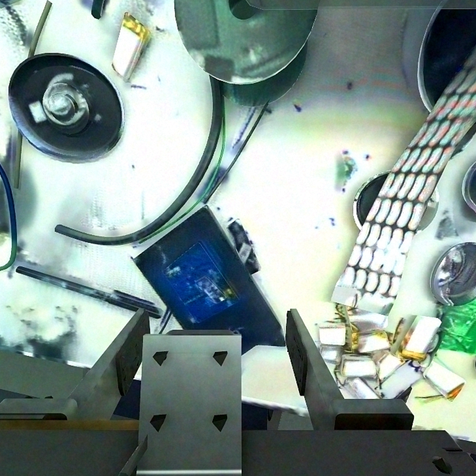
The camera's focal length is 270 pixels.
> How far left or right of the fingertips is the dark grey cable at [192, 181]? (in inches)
Probably 1.0 in left.
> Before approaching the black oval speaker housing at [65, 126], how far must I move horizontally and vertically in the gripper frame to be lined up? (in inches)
Shift 5.2 in left and 5.2 in up.
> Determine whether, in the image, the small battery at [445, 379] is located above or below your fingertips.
The small battery at [445, 379] appears below the fingertips in the image.
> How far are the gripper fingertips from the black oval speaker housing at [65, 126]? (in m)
Around 0.206 m, I'd say.
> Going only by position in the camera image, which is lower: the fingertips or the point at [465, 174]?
In the camera image, the fingertips appear lower than the point at [465, 174].
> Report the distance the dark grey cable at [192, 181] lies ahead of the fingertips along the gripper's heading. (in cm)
Around 7.9 cm to go.
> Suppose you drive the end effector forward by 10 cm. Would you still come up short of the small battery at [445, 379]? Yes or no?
No
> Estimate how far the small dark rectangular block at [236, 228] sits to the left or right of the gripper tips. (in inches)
I'd say 0.5 in right.
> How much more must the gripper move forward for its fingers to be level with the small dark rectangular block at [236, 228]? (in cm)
I'd say 7.8 cm.
